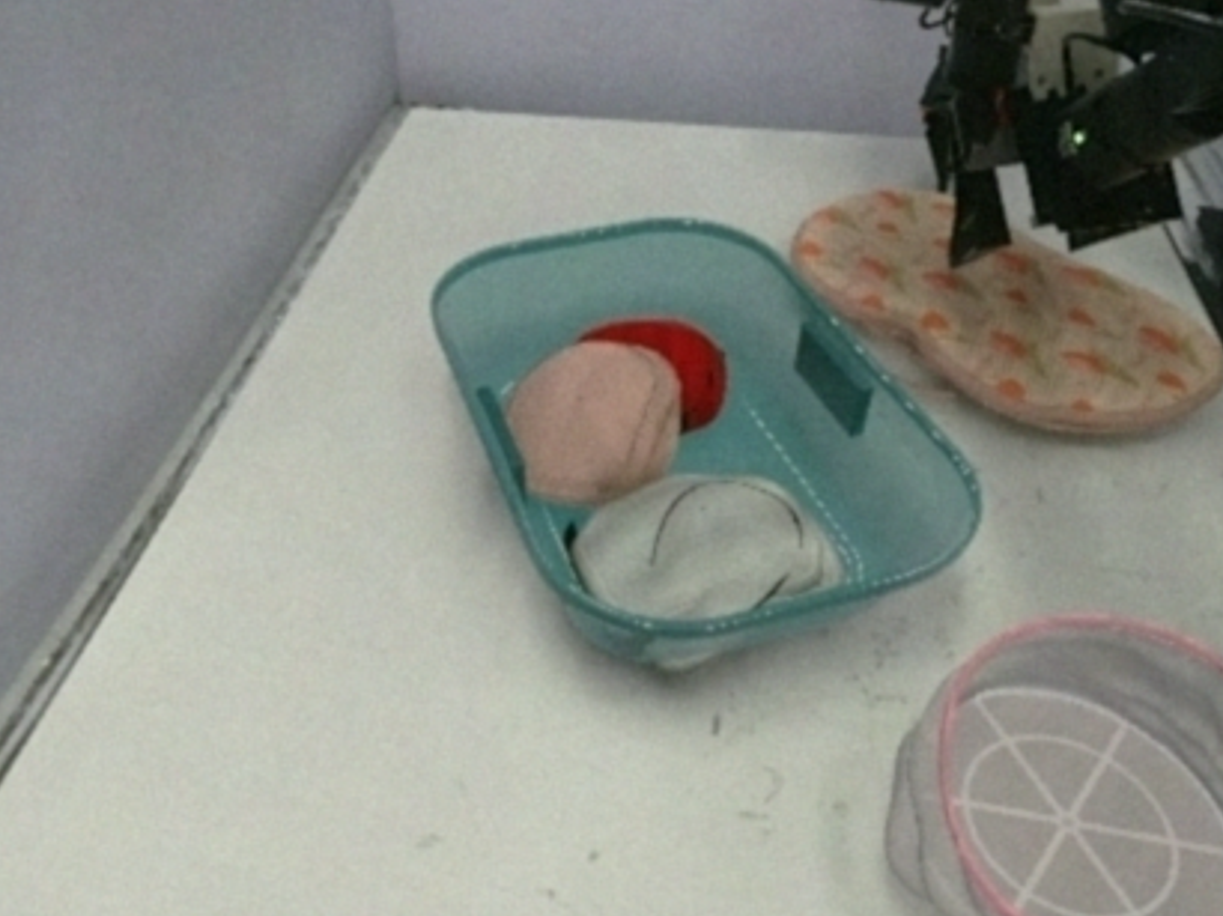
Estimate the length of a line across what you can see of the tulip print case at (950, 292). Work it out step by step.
Physical span: about 31.4 cm
Opposite edges: (802, 222), (1195, 409)
Apparent span = sqrt((1195 - 802)^2 + (409 - 222)^2) = 435 px
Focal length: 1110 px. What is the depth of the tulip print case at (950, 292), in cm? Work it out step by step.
Distance from the camera = focal length * physical span / apparent span = 1110 * 31.4 / 435 = 80.1 cm
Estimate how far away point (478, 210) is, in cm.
100.1
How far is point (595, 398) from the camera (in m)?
0.69
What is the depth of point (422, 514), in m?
0.70
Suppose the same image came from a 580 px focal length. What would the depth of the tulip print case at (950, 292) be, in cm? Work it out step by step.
Distance from the camera = focal length * physical span / apparent span = 580 * 31.4 / 435 = 41.9 cm
